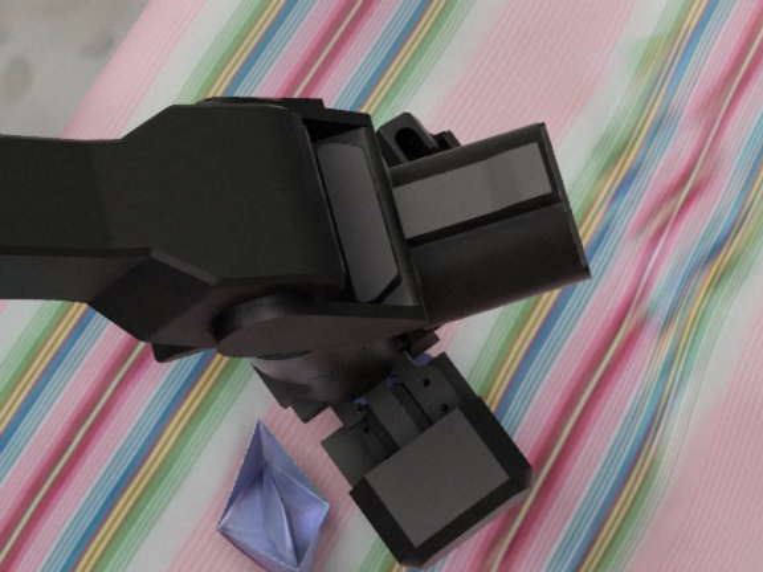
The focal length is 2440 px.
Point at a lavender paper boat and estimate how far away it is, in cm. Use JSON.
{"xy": [288, 505], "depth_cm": 102.2}
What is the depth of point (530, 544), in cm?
103.1
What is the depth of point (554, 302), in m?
1.076
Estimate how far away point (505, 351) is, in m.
1.068
